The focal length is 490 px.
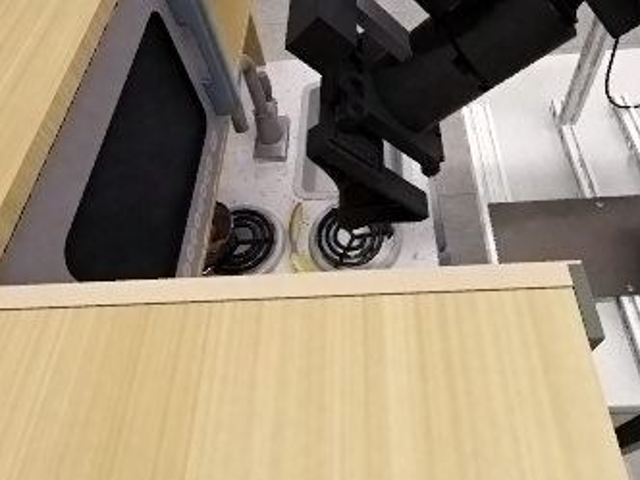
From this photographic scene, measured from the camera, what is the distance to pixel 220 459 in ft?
0.489

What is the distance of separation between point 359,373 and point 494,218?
497mm

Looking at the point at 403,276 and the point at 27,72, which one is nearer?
the point at 403,276

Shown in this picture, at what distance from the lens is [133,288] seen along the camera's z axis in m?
0.183

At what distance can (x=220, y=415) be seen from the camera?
0.155 m

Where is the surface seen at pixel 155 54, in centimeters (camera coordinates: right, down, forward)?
(-12.5, -14.4, 37.5)

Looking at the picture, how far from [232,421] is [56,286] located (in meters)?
0.087

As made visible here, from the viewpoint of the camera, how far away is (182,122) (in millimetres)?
422

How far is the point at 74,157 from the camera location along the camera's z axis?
0.868 ft

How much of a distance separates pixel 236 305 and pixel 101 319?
0.157 feet

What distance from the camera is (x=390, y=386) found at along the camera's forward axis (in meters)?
0.152

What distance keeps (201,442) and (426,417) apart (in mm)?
67

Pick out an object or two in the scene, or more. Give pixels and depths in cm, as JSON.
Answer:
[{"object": "microwave door", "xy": [137, 189], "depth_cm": 34.5}]

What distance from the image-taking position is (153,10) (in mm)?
358

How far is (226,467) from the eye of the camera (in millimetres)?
148

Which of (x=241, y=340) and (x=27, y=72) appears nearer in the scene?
(x=241, y=340)

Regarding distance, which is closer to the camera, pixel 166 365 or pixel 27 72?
pixel 166 365

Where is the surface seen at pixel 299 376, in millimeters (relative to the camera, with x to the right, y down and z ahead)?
(-5, 42, 157)
